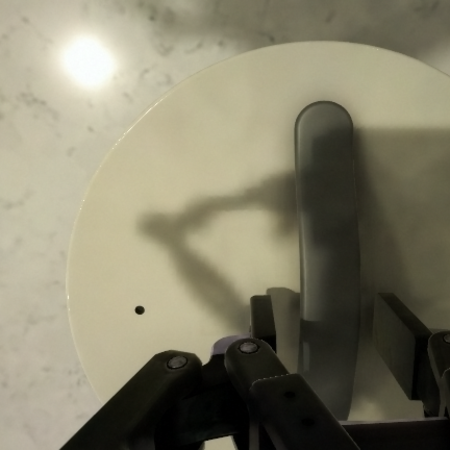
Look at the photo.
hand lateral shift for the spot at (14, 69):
Left 16.9 centimetres
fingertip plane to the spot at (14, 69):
14.0 centimetres
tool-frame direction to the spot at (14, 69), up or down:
Up
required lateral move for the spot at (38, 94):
Left
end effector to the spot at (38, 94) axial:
14.0 centimetres
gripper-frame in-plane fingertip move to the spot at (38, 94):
Left 15.6 centimetres, then up 8.9 centimetres
